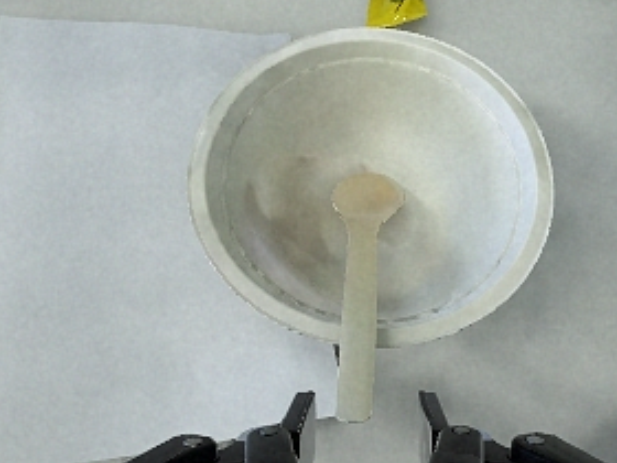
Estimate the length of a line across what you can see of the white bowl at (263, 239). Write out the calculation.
Physical size ≈ 15.3 cm
Opposite edges: (187, 187), (552, 187)
Apparent size = 552 − 187 = 365 px
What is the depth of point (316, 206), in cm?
25.9
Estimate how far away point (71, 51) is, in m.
0.300
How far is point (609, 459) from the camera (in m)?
0.215
